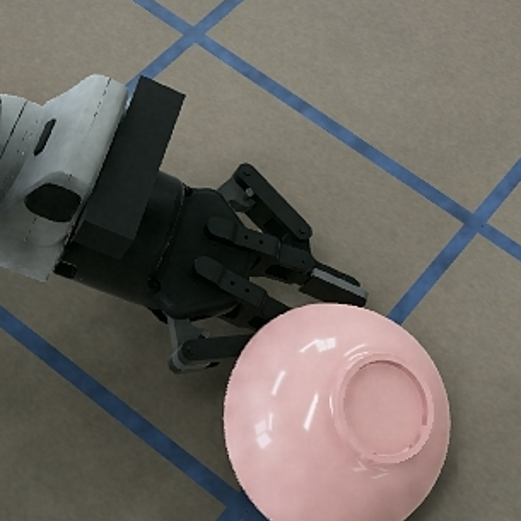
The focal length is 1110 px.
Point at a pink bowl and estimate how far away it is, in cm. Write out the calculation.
Location: (330, 427)
Edges: (251, 338), (418, 505)
Size in pixels = sqrt((418 - 251)**2 + (505 - 338)**2) = 236 px
Actual size ~ 12.5 cm
Distance from the camera = focal length * actual size / size in pixels = 1110 * 12.5 / 236 = 58.8 cm
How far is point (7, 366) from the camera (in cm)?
64.2
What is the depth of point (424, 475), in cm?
58.3
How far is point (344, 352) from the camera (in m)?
0.573
